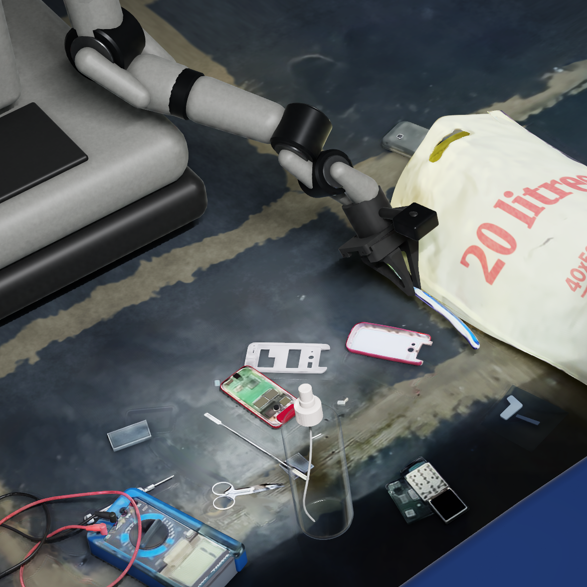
how far is it point 160,155 to the red phone housing at 261,394
Report lengths in feet.
Answer: approx. 1.2 ft
Guess how far the red phone housing at 261,394 is from the lens. Report lengths in feet.
Answer: approx. 8.7 ft
What's the camera's distance to point 387,524 in feet?
Answer: approx. 8.1 ft
Would you say the clear plastic spray bottle at 315,450 sits under 10 ft away from the camera? Write 1 for yes and 0 for no.
Answer: 1
What's the 3D distance the clear plastic spray bottle at 315,450 to point 428,445 in feet?
Answer: approx. 0.8 ft
Check whether the distance from the camera to point 392,505 exceeds 5.3 ft. Write 1 for yes and 0 for no.
Answer: 1
From the camera, how far is point 310,225 in feet?
Answer: approx. 9.4 ft
how far point 310,225 from point 392,505
Report lengths in feet.
Answer: approx. 1.7 ft
